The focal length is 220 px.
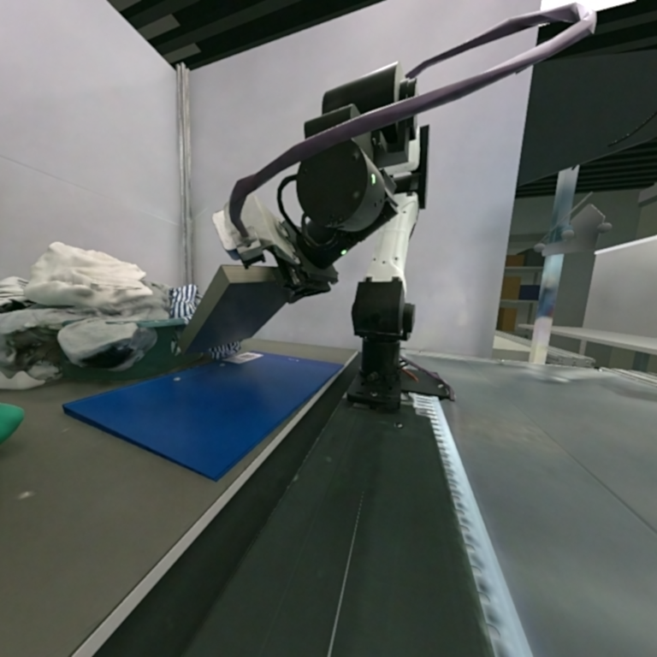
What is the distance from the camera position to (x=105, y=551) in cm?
11.9

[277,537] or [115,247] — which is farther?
[115,247]

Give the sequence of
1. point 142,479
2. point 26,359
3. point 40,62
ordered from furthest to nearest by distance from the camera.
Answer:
1. point 40,62
2. point 26,359
3. point 142,479

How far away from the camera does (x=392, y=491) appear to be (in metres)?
0.159

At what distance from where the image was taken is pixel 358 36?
0.611 meters

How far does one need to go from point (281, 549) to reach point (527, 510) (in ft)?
0.536

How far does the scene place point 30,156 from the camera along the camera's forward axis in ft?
1.661

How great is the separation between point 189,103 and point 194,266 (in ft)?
1.890

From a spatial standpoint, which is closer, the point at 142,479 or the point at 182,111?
the point at 142,479

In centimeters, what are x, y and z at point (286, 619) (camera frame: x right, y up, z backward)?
(-1.8, -12.4, -9.5)

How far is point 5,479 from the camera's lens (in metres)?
0.161

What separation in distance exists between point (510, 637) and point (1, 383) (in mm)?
558

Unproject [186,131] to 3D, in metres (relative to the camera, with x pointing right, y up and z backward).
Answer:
(-0.513, 0.714, -0.803)

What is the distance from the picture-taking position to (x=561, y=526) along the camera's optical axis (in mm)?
140

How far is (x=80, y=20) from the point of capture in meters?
0.562

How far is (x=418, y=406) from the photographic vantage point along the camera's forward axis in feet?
0.960

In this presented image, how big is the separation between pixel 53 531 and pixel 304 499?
5.67 inches

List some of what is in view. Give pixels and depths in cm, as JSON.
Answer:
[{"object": "grey cloth", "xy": [32, 334], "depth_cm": 28.8}, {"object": "dark teal basket", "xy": [163, 358], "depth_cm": 37.5}, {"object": "book", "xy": [231, 308], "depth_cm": 29.1}, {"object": "blue folder", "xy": [228, 411], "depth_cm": 25.9}, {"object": "white cloth", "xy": [51, 281], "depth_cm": 32.6}]
